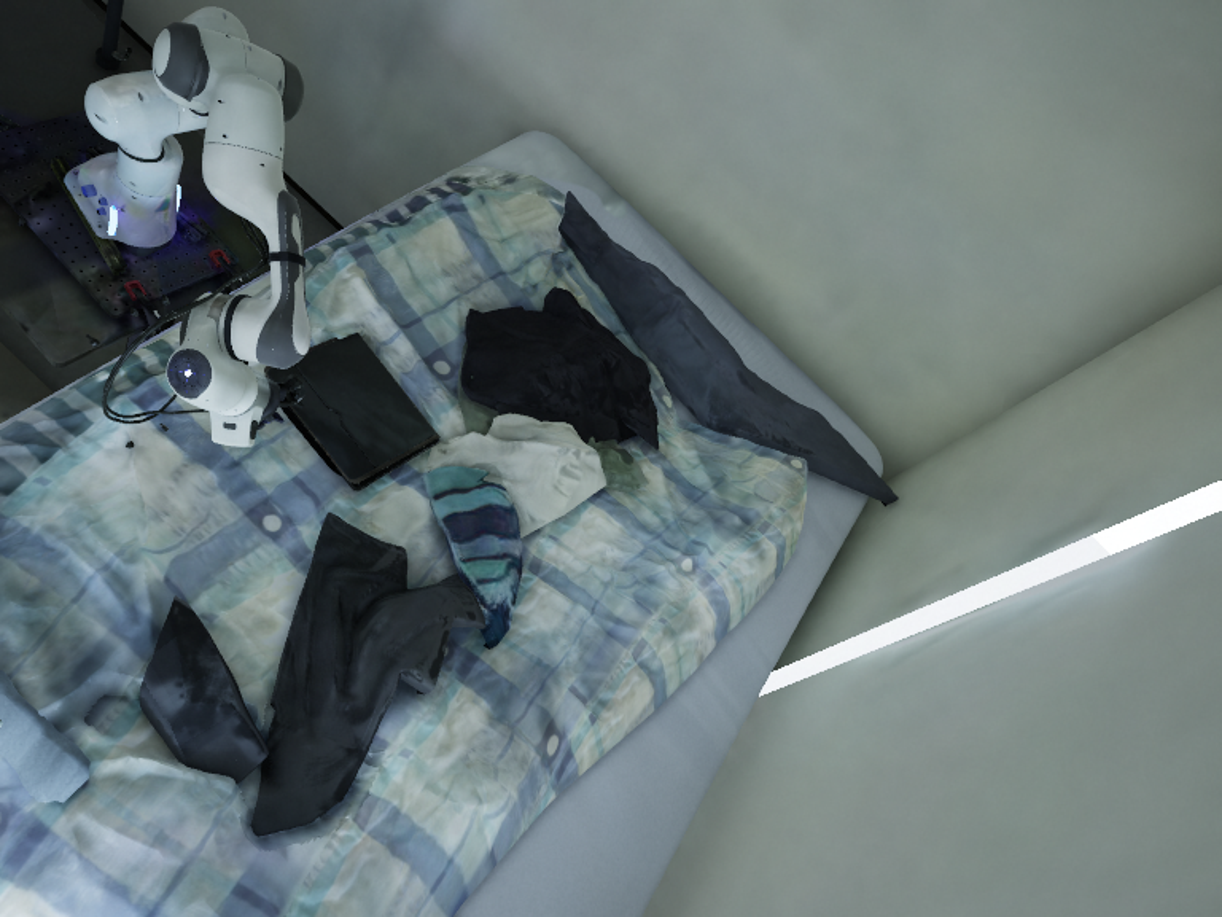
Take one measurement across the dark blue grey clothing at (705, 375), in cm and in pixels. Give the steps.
Real size: about 18.3 cm
Opposite edges: (682, 402), (731, 347)
Size in pixels = sqrt((731 - 682)^2 + (402 - 347)^2) = 74 px
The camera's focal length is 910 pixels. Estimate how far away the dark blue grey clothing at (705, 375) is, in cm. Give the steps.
Depth = focal length * real size / size in pixels = 910 * 18.3 / 74 = 225.0 cm
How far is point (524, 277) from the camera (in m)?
2.170
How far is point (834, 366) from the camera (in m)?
2.532
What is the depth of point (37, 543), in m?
1.378
